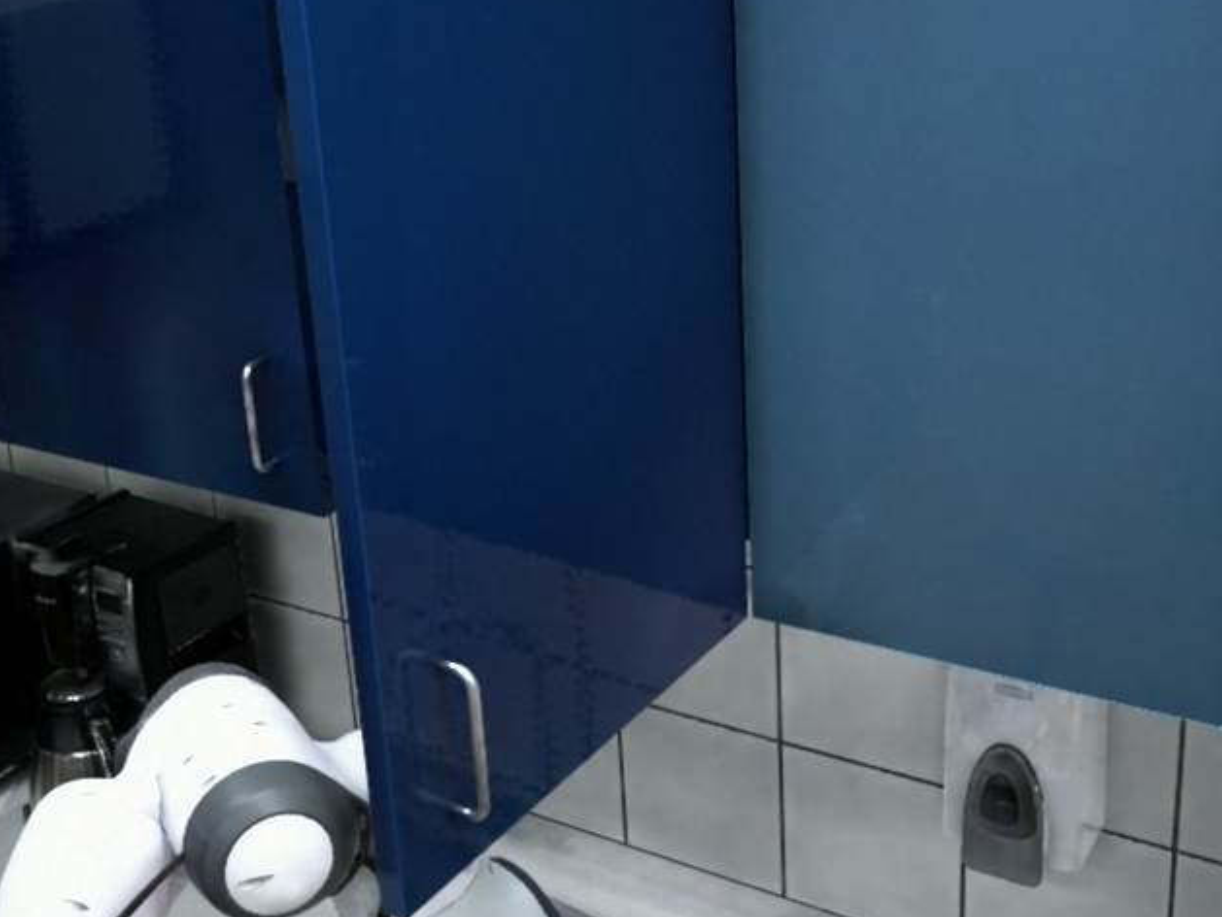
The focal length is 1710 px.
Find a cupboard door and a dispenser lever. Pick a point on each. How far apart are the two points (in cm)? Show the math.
Cupboard door: at (535, 263), depth ≈ 104.4 cm
Dispenser lever: at (997, 816), depth ≈ 158.0 cm
Gap across the image ≈ 66.1 cm
Depth gap = 158.0 − 104.4 = 53.6 cm
Straight-line distance = √(gap across the image² + depth gap²) = √(66.1² + 53.6²) = 85.1 cm
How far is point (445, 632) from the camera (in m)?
1.02
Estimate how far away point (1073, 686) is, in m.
1.21
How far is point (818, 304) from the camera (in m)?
1.23
